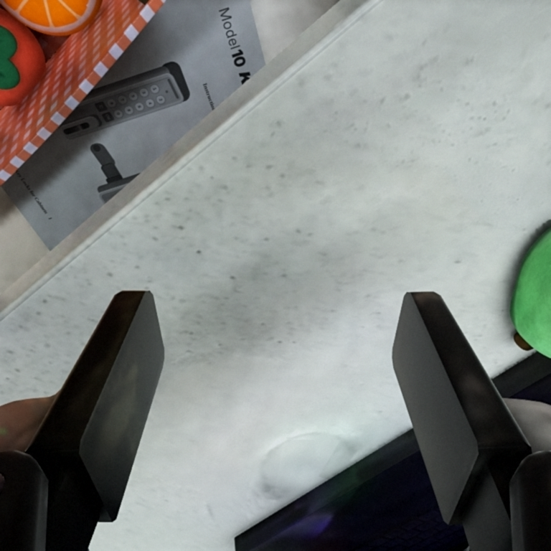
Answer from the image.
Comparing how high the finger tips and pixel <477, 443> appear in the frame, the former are higher.
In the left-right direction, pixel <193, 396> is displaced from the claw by 4.8 cm left.
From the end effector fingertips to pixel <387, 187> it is 10.4 cm.
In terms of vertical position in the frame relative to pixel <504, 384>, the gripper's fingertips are further up.
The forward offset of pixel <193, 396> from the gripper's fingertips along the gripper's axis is 8.1 cm.
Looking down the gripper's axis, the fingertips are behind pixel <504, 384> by 10.5 cm.
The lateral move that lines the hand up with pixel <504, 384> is 15.1 cm right.
